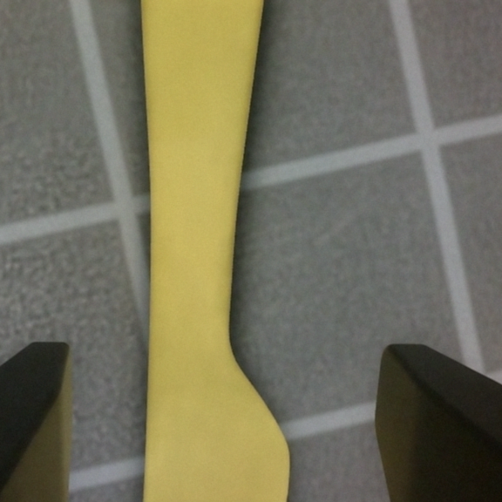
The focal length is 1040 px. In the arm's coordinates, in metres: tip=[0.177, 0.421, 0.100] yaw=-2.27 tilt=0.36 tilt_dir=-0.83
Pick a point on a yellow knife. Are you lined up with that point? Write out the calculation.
Yellow knife: pixel (209, 459)
Where the gripper would land: (183, 344)
Offset right in the image ≈ 0.004 m
Offset up in the image ≈ -0.017 m
Image right, in the arm's axes = (cos(yaw), sin(yaw)) = (cos(-2.27), sin(-2.27)) = (-0.644, -0.765)
Image up, in the arm's axes = (-sin(yaw), cos(yaw)) = (0.765, -0.644)
Move = offset right × image right + offset up × image up = 0.004 × (-0.644, -0.765) + (-0.017) × (0.765, -0.644) = (-0.016, 0.008) m
Goal = tip + move = (0.177, 0.421) + (-0.016, 0.008) = (0.161, 0.429) m
Distance to move = √((-0.016)² + 0.008²) = 0.018 m
Lined up (within 0.02 m)? 0.018 < 0.02, so yes
